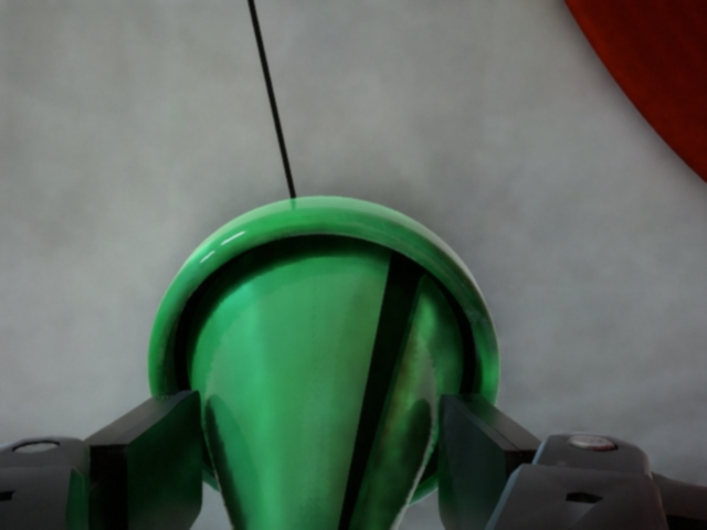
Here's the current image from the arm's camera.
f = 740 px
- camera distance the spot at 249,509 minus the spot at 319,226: -3.3 centimeters
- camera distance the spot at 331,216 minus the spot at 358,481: 2.8 centimeters
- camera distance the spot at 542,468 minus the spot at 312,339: -5.8 centimeters
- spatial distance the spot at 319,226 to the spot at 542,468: 7.8 centimeters
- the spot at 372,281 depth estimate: 13.1 centimeters
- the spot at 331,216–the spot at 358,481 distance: 4.8 centimeters
